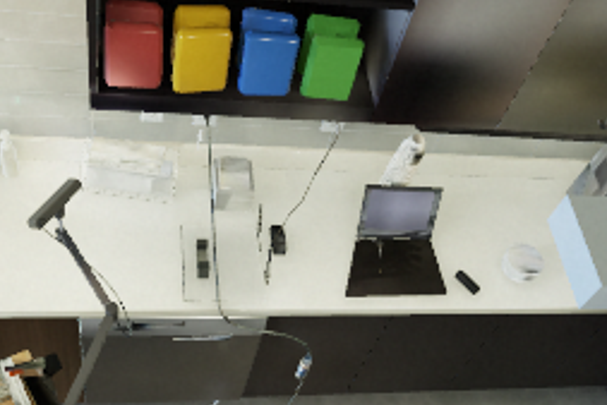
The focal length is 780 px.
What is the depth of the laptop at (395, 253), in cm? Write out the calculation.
Physical size ≈ 37.7 cm
Opposite edges: (395, 185), (395, 296)
Size in the image = 296 - 185 = 111 px
Distance from the camera = focal length · physical size / size in the image = 780 · 37.7 / 111 = 264.9 cm
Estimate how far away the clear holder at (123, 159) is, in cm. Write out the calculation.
Physical size ≈ 30.6 cm
Opposite edges: (81, 162), (177, 176)
Size in the image = √((177 - 81)² + (176 - 162)²) = 97 px
Distance from the camera = focal length · physical size / size in the image = 780 · 30.6 / 97 = 246.1 cm
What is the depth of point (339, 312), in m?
2.56
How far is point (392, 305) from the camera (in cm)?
259.1
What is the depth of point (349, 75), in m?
2.05
